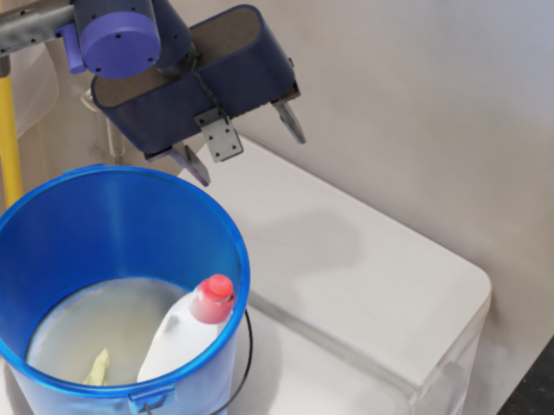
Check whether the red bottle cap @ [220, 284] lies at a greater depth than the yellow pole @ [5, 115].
no
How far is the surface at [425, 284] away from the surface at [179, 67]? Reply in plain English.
The surface at [425, 284] and the surface at [179, 67] are 0.58 m apart.
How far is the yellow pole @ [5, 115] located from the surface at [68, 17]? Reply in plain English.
The distance separating the yellow pole @ [5, 115] and the surface at [68, 17] is roughly 0.69 m.
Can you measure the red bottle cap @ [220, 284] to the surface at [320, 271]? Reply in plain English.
The Euclidean distance from the red bottle cap @ [220, 284] to the surface at [320, 271] measures 0.35 m.
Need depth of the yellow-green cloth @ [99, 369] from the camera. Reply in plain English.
The distance between the lens and the yellow-green cloth @ [99, 369] is 1.69 m.
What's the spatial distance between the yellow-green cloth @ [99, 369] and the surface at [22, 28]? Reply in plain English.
The surface at [22, 28] lies at a distance from the yellow-green cloth @ [99, 369] of about 0.53 m.
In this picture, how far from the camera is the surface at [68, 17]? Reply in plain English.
The z-distance from the camera to the surface at [68, 17] is 1.25 m.
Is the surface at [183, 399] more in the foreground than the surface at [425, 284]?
yes
